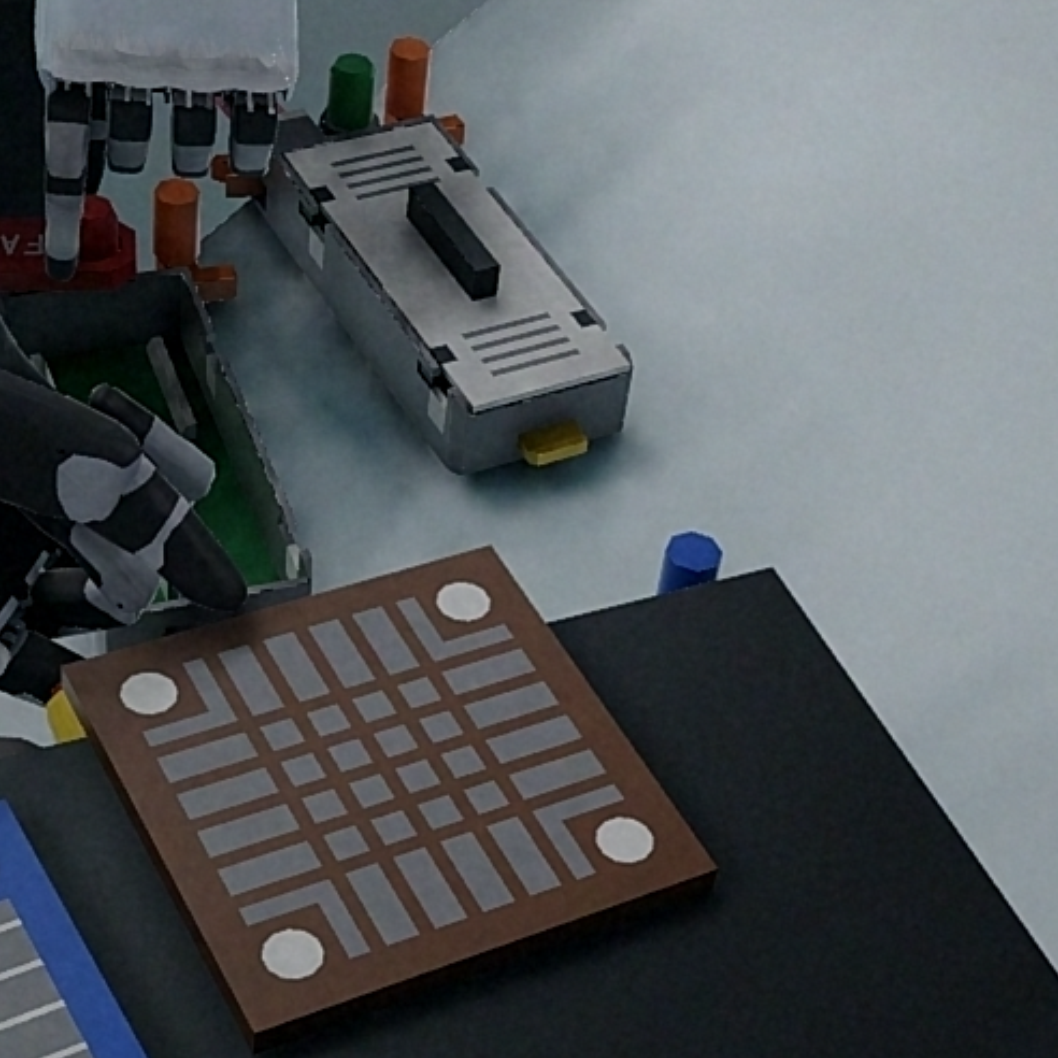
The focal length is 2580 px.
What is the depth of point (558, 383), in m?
0.87
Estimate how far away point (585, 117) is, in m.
1.04
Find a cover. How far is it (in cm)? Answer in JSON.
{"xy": [465, 304], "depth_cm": 89.5}
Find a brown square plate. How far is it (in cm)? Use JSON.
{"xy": [420, 816], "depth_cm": 59.8}
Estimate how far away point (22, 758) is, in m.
0.61
